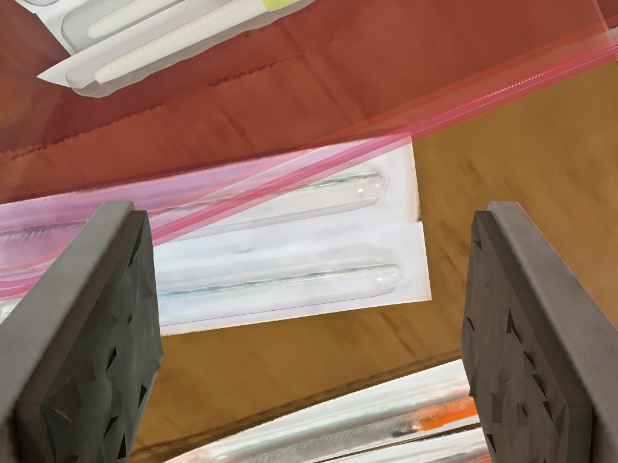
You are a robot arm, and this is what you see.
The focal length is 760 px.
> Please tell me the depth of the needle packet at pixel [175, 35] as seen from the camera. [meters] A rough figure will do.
0.16m.
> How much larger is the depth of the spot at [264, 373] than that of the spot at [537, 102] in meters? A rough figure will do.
0.06m.
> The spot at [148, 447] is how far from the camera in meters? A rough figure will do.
0.27m.
